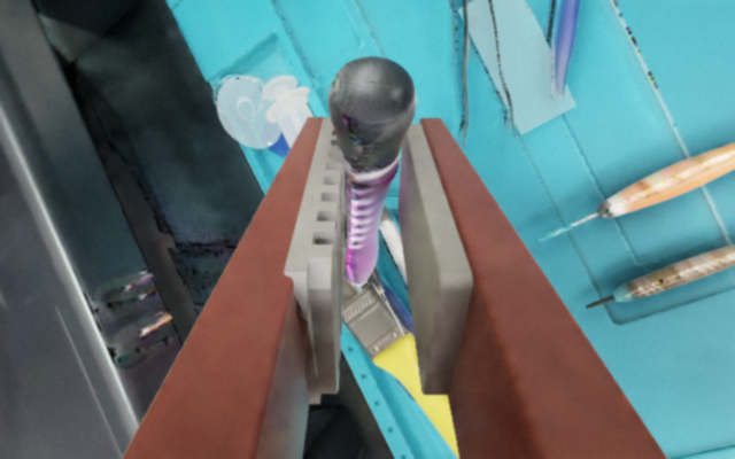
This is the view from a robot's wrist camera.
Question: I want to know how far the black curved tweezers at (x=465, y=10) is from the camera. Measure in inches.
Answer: 6.4 in

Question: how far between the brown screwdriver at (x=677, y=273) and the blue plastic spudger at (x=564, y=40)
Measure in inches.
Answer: 4.0 in

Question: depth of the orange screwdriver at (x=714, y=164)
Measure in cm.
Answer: 14.4 cm

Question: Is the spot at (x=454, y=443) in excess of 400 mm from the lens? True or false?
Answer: False

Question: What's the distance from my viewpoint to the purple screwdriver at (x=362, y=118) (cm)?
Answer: 4.5 cm

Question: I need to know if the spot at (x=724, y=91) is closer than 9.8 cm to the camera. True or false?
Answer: False

